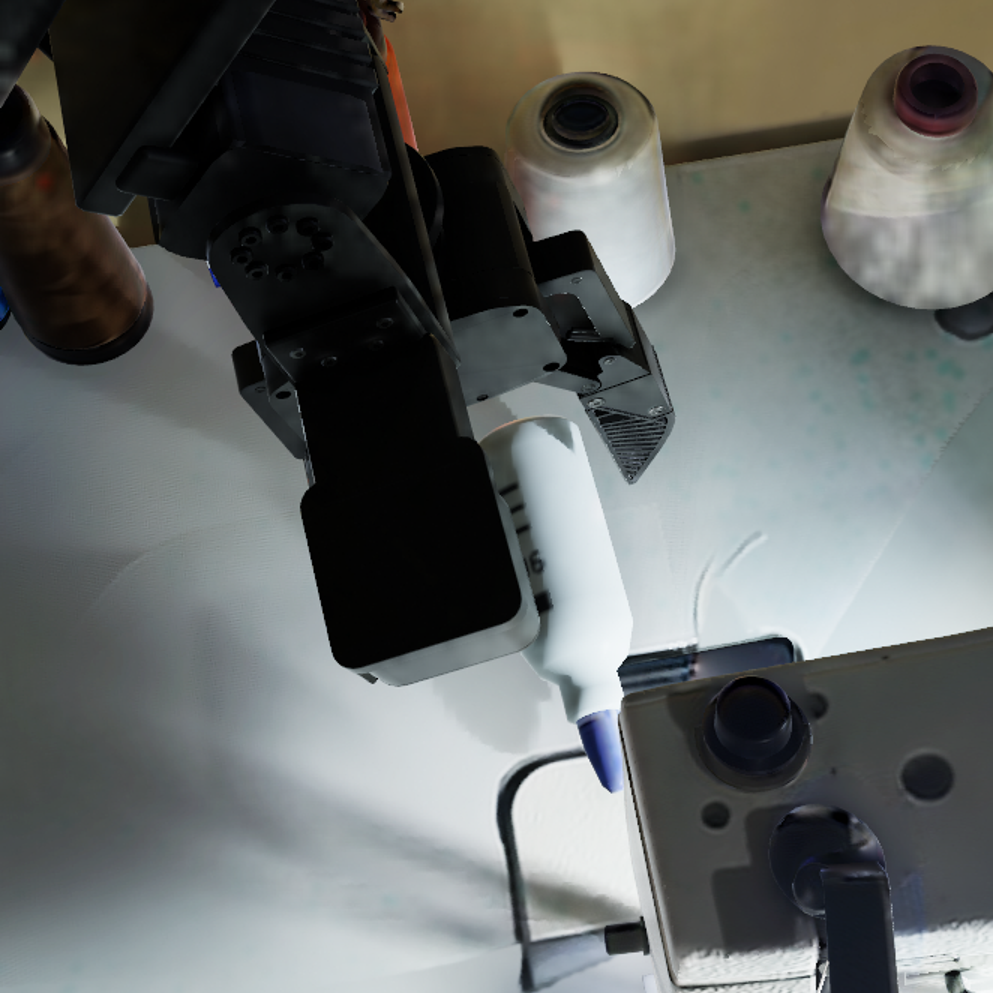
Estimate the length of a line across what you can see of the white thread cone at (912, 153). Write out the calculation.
Actual span ≈ 9.7 cm
Endpoints: (893, 55), (944, 308)
Apparent span = sqrt((944 - 893)^2 + (308 - 55)^2) = 258 px
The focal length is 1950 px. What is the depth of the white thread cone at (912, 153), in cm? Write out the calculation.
Depth = focal length * actual span / apparent span = 1950 * 9.7 / 258 = 73.3 cm
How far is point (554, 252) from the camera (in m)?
0.553
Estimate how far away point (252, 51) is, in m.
0.426
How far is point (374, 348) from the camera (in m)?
0.468
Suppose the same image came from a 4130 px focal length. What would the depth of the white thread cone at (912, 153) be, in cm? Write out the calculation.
Depth = focal length * actual span / apparent span = 4130 * 9.7 / 258 = 155.3 cm
